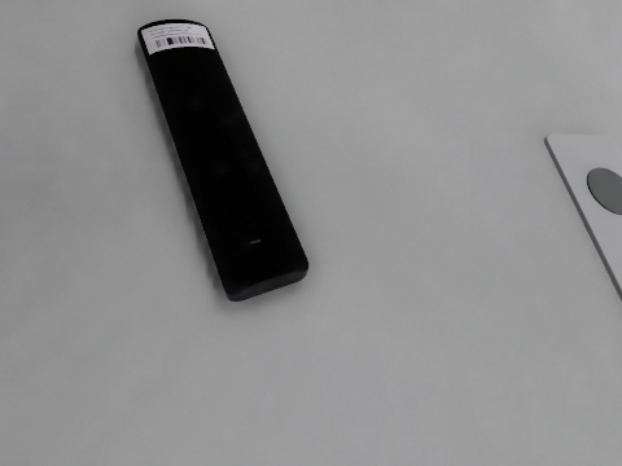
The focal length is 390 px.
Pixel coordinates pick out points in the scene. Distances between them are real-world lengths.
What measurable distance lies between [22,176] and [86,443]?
10.6 centimetres

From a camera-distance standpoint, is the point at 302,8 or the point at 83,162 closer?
the point at 83,162

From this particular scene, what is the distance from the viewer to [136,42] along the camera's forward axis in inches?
8.39

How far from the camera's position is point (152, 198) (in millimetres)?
174

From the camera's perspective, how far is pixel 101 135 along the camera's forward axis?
18.4 cm

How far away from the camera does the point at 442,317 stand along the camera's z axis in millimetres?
172

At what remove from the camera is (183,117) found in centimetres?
18.1

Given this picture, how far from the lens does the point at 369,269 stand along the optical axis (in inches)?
6.95

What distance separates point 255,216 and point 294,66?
110 millimetres

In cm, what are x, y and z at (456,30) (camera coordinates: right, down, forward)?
(10.6, -14.7, 27.5)

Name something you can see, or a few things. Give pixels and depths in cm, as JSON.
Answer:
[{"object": "black remote control", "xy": [262, 228], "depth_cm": 16.2}]

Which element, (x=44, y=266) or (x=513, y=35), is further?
(x=513, y=35)

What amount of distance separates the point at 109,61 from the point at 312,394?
185mm

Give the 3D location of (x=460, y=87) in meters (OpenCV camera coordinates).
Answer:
(0.098, -0.095, 0.247)

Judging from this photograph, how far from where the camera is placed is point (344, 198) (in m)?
0.192

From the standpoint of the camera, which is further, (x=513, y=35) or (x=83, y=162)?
(x=513, y=35)

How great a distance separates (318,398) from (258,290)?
4.7cm

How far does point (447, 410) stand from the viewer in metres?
0.154
